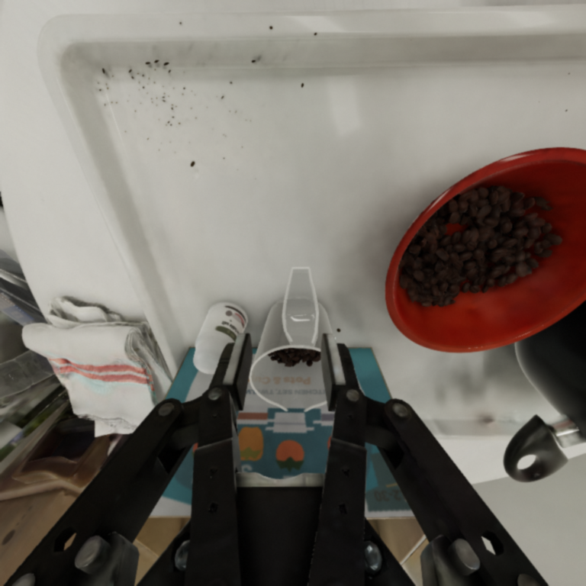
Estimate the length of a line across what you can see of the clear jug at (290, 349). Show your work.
Real size ≈ 13.9 cm
Opposite edges: (286, 411), (297, 267)
Size in the image = √((297 − 286)² + (411 − 267)²) = 144 px
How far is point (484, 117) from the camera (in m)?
0.173
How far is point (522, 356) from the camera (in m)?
0.252
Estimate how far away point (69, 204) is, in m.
0.216
